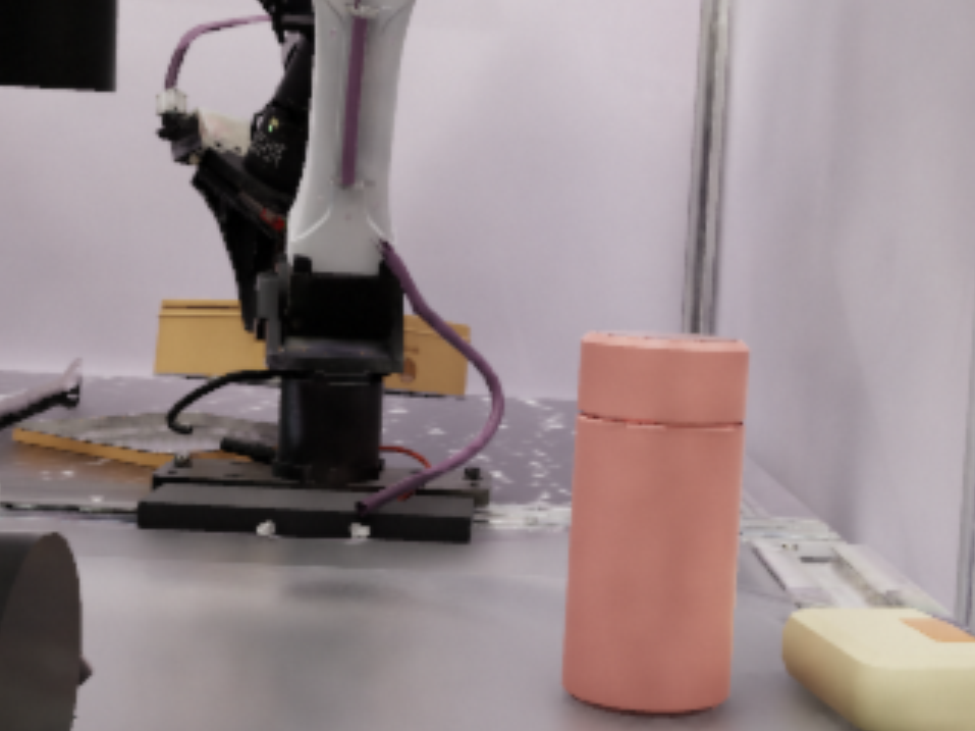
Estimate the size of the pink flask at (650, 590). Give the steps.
True size: about 10.1 cm
Endpoints: (643, 715), (660, 425)
Size in pixels = sqrt((660 - 643)^2 + (715 - 425)^2) = 290 px
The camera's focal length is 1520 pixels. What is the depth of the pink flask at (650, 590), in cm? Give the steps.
Depth = focal length * true size / size in pixels = 1520 * 10.1 / 290 = 52.9 cm
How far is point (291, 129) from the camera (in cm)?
107.2
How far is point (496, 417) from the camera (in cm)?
96.1
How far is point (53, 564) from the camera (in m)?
0.253
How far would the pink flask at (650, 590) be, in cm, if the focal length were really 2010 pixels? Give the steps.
Depth = focal length * true size / size in pixels = 2010 * 10.1 / 290 = 70.0 cm
